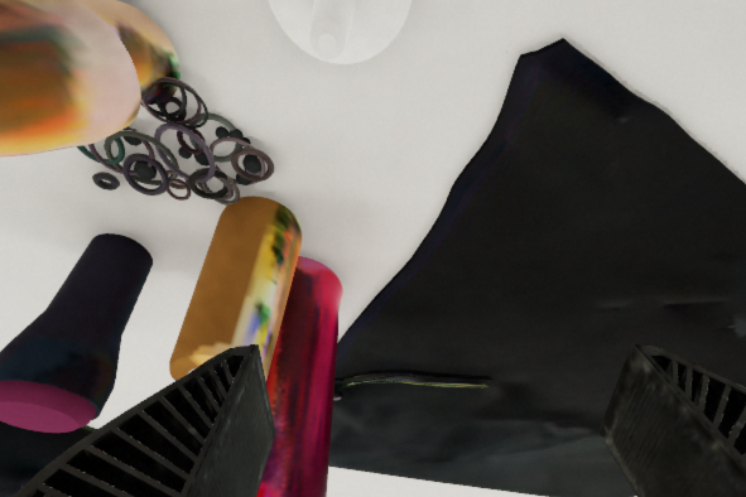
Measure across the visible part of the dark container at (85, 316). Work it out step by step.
Real span ≈ 12.0 cm
Opposite edges: (23, 428), (129, 238)
Span in pixels = sqrt((129 - 23)^2 + (428 - 238)^2) = 218 px
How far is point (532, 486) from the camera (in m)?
0.699
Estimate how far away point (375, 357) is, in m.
0.385
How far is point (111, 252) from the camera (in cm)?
25.8
